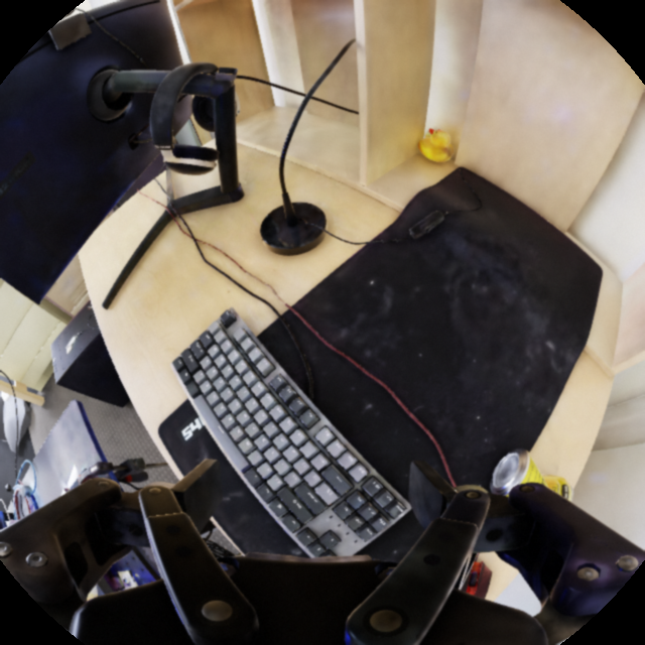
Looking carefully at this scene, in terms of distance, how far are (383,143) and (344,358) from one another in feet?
1.317

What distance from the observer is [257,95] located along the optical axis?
699 mm

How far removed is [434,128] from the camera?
1.705 ft

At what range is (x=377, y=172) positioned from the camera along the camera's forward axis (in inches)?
19.25

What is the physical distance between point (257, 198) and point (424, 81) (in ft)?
1.438

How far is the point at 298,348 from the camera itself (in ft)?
1.223

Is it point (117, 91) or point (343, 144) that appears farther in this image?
point (343, 144)

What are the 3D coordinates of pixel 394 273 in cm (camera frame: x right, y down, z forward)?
(11.2, -7.6, 41.6)

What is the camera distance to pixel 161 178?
0.659 metres

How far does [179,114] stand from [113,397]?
48.50 inches

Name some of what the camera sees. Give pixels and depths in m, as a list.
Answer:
- headphones [187, 165]: 0.380 m
- black desk mat [507, 355]: 0.338 m
- yellow rubber duck [434, 148]: 0.493 m
- black gooseneck stand [285, 226]: 0.460 m

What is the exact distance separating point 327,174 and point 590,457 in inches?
43.43

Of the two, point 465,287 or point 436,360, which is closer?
point 436,360

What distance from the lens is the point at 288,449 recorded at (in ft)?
0.952

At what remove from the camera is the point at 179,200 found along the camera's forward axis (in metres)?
0.547

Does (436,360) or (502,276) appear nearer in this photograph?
(436,360)

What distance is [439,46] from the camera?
330mm

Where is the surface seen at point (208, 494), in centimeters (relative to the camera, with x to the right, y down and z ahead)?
(-4.6, 7.0, 9.0)
